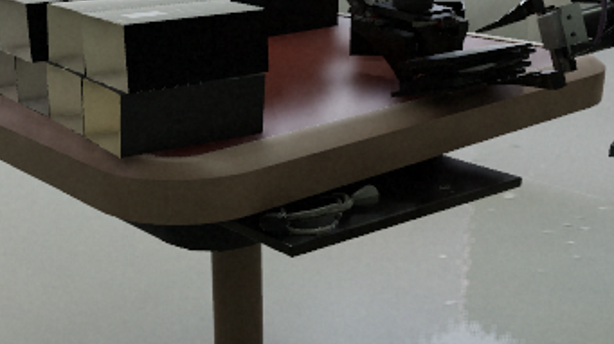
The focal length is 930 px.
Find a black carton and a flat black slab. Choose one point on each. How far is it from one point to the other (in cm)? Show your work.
Black carton: pixel (148, 47), depth: about 97.4 cm
Flat black slab: pixel (451, 58), depth: about 114.9 cm
Gap in the image plane: about 36.0 cm
Depth gap = 114.9 - 97.4 = 17.5 cm
Straight-line distance = sqrt(gap in the image plane^2 + depth gap^2) = sqrt(36.0^2 + 17.5^2) = 40.0 cm
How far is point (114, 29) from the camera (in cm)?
105.6
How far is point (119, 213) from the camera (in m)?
1.012
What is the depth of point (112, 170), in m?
1.005
